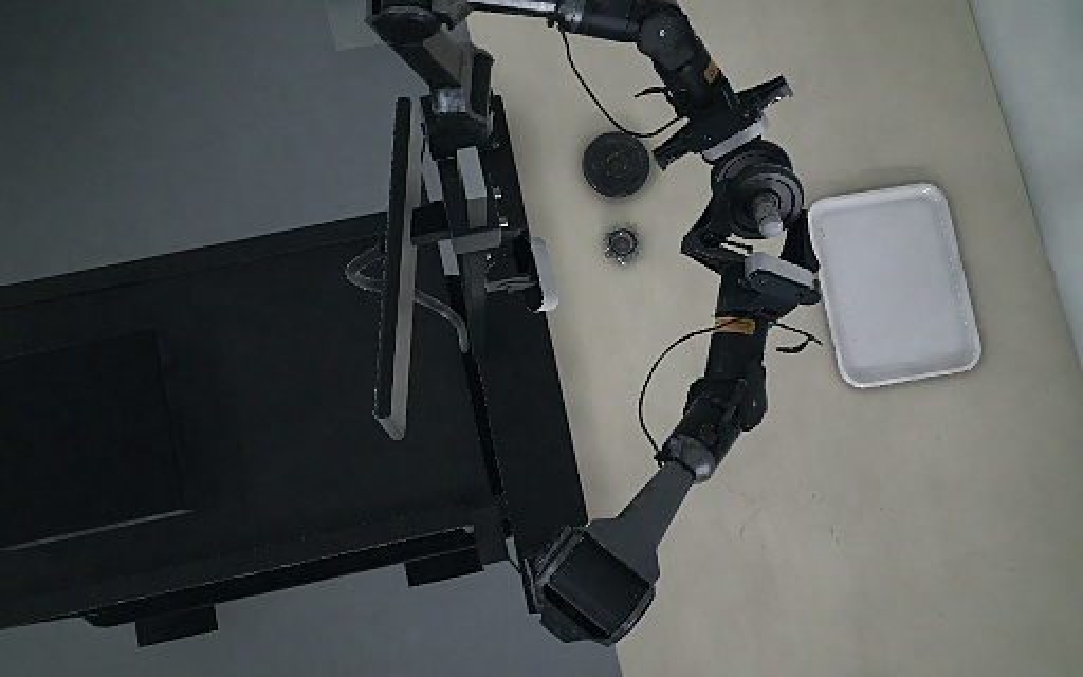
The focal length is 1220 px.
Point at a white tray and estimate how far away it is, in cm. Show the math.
Position in the image: (908, 318)
Endpoints: (873, 190), (914, 378)
Size in the image = sqrt((914 - 873)^2 + (378 - 190)^2) = 192 px
Real size ≈ 26.3 cm
Depth = focal length * real size / size in the image = 1220 * 26.3 / 192 = 167.1 cm
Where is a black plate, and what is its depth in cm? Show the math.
Position in the image: (620, 147)
Endpoints: (592, 140), (639, 187)
Size in the image = sqrt((639 - 592)^2 + (187 - 140)^2) = 66 px
Real size ≈ 9.1 cm
Depth = focal length * real size / size in the image = 1220 * 9.1 / 66 = 168.2 cm
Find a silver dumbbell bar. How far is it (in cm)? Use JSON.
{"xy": [773, 223], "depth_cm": 127.8}
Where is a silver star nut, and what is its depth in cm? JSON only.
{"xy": [620, 259], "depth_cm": 164.0}
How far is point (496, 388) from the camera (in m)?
1.58
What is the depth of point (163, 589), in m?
1.53
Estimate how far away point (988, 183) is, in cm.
169.6
